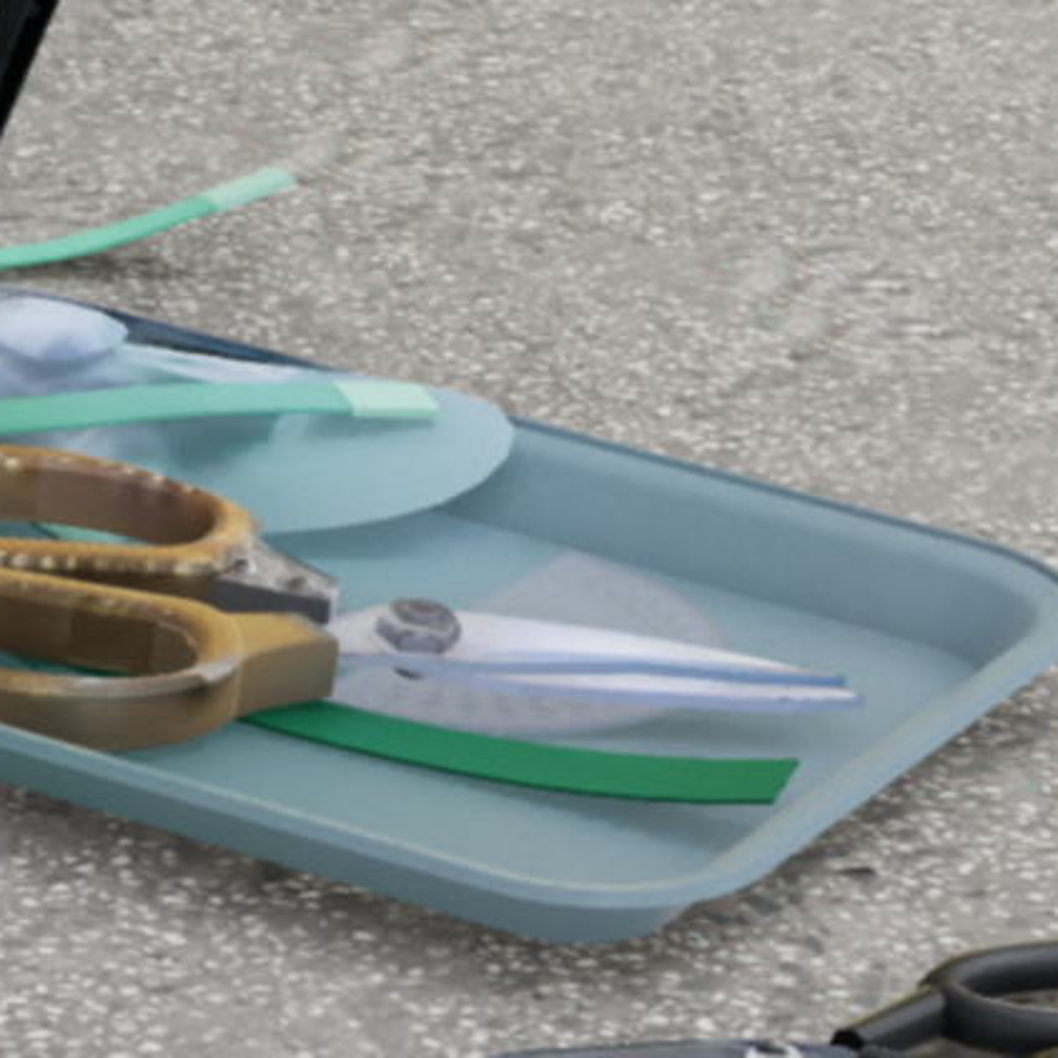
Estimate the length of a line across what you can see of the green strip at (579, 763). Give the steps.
Physical size ≈ 10.5 cm
Opposite edges: (236, 720), (783, 789)
Size in pixels = sqrt((783 - 236)^2 + (789 - 720)^2) = 551 px
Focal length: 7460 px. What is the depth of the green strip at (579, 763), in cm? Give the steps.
Distance = focal length * physical size / size in pixels = 7460 * 10.5 / 551 = 142.2 cm
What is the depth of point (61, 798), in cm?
133.2
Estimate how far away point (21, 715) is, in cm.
134.8
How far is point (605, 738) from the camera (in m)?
1.387
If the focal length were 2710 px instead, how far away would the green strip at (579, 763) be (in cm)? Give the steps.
Distance = focal length * physical size / size in pixels = 2710 * 10.5 / 551 = 51.6 cm
